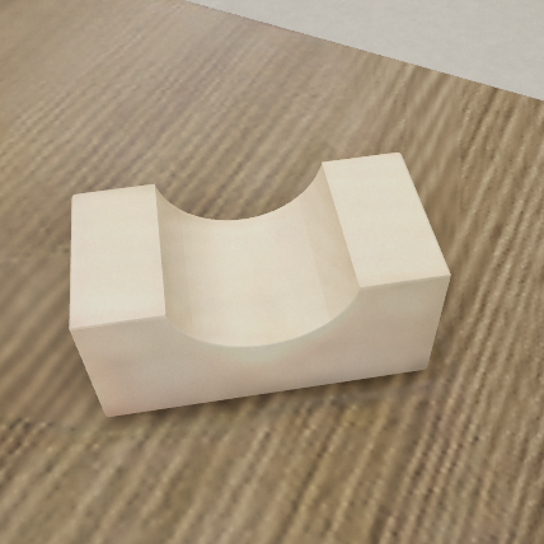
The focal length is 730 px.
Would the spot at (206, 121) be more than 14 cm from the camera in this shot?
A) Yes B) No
A) Yes
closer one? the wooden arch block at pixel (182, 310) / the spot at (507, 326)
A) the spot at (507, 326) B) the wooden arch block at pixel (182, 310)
B) the wooden arch block at pixel (182, 310)
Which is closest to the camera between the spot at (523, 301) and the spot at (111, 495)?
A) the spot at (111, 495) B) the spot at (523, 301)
A) the spot at (111, 495)
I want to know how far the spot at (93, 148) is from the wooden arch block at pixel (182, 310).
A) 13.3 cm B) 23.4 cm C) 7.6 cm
C) 7.6 cm
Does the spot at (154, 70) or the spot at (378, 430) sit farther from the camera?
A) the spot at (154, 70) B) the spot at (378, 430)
A) the spot at (154, 70)
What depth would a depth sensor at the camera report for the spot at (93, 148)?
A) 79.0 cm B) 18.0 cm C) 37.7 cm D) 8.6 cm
B) 18.0 cm
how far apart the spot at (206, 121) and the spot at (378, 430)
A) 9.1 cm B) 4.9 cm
A) 9.1 cm
